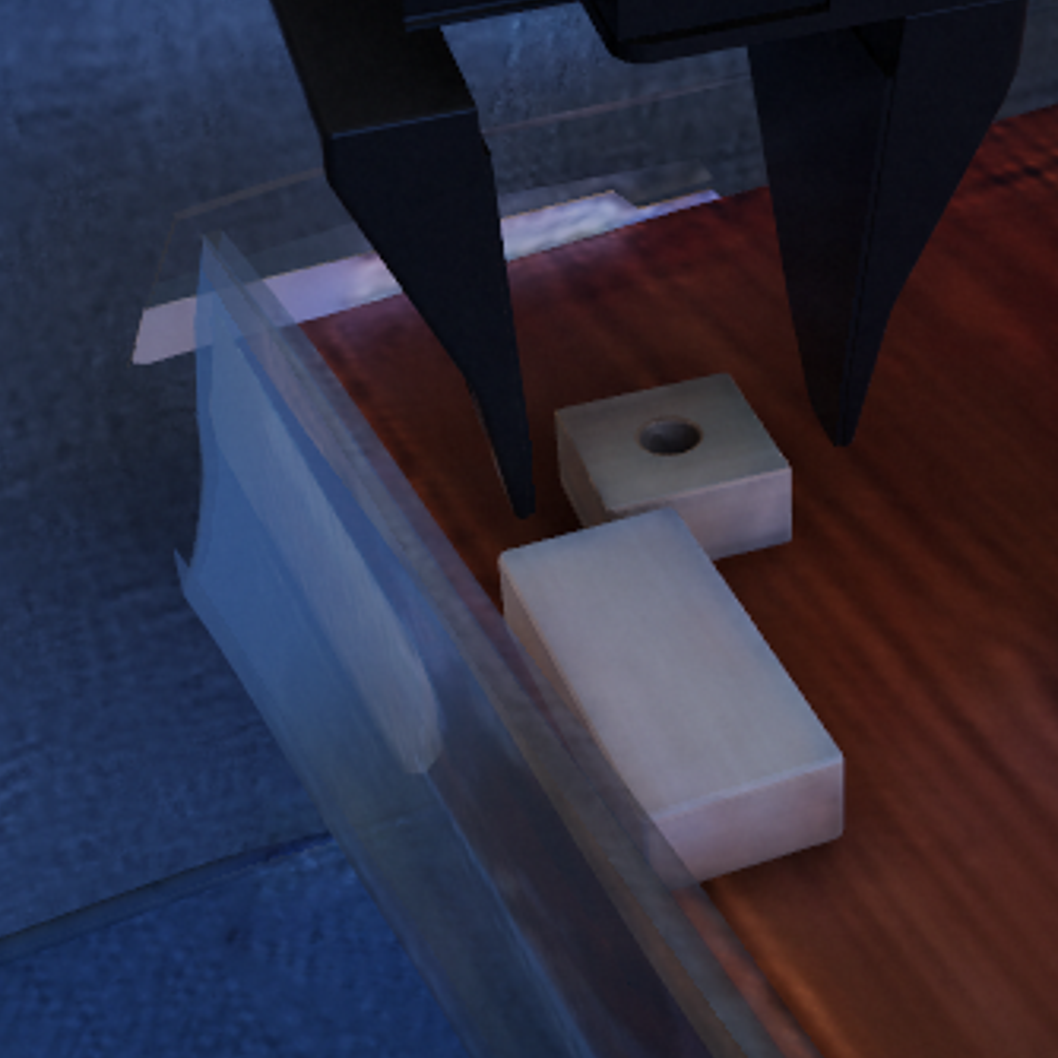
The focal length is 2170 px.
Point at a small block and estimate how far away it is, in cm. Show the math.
Location: (723, 473)
Edge pixels: (570, 499), (778, 452)
Span in the image = sqrt((778 - 570)**2 + (499 - 452)**2) = 213 px
Physical span ~ 3.5 cm
Distance from the camera = focal length * physical span / span in the image = 2170 * 3.5 / 213 = 35.7 cm
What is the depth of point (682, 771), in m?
0.285
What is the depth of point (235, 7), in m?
0.544
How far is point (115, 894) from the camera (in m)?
0.642
